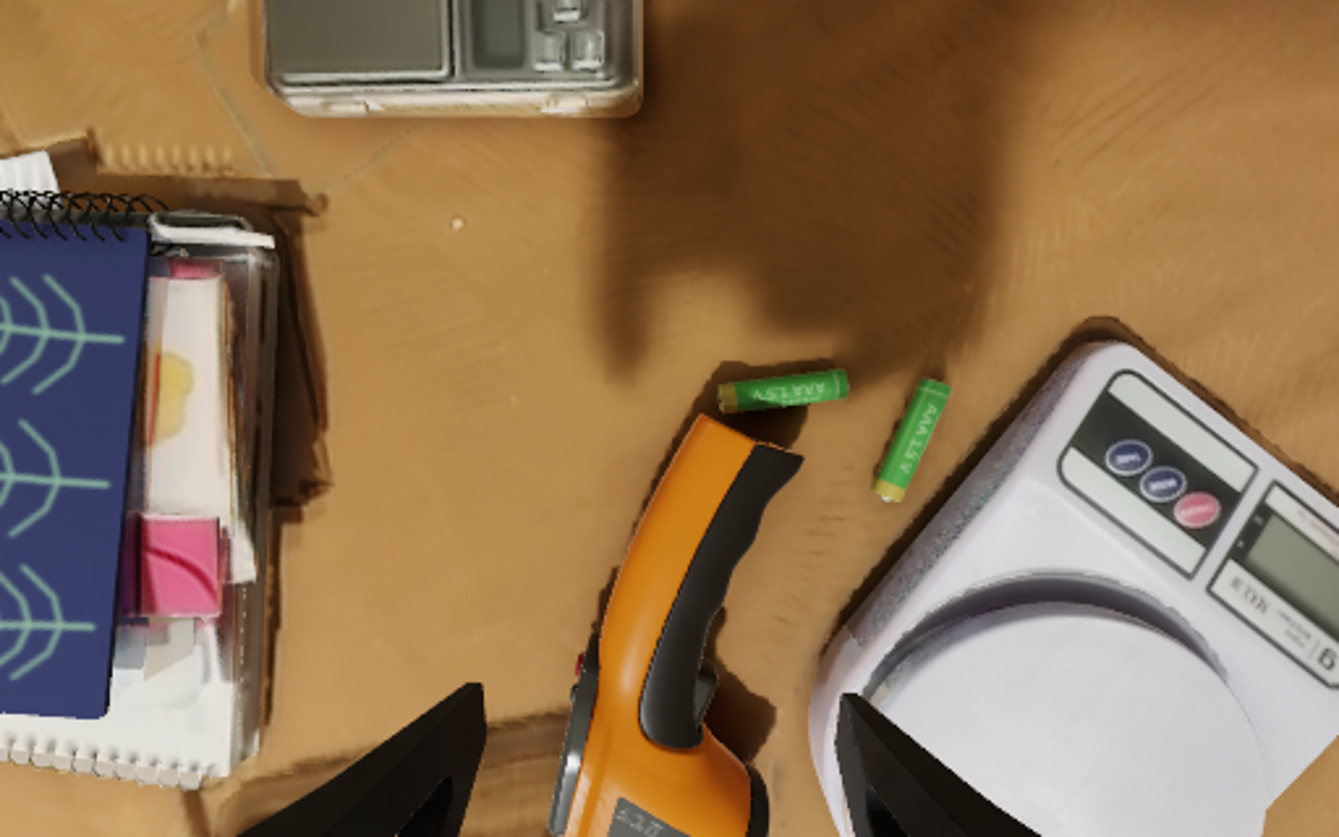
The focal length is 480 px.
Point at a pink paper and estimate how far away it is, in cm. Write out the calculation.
Position in the image: (163, 558)
Edge pixels: (169, 512), (169, 616)
Apparent size = 616 - 512 = 104 px
Actual size ≈ 3.3 cm
Distance from the camera = focal length * actual size / apparent size = 480 * 3.3 / 104 = 15.2 cm
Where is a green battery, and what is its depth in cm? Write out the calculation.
Position in the image: (804, 388)
Edge pixels: (716, 399), (847, 383)
Apparent size = sqrt((847 - 716)^2 + (399 - 383)^2) = 132 px
Actual size ≈ 4.4 cm
Distance from the camera = focal length * actual size / apparent size = 480 * 4.4 / 132 = 16.0 cm
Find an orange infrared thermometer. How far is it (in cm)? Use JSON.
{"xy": [725, 477], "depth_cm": 14.9}
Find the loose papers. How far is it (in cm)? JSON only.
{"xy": [247, 571], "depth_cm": 15.2}
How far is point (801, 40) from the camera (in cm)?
16.4
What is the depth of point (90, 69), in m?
0.170
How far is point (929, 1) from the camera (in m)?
0.162
